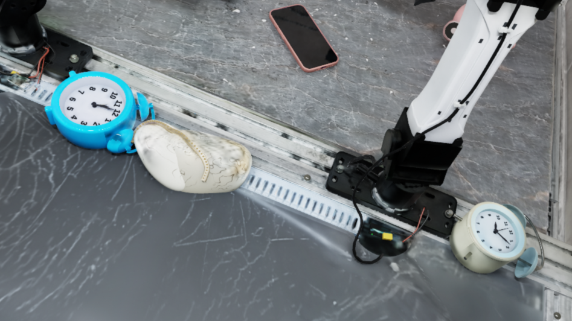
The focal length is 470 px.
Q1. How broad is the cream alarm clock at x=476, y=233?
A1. 9.5 centimetres

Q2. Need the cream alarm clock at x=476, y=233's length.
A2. 13.8 centimetres

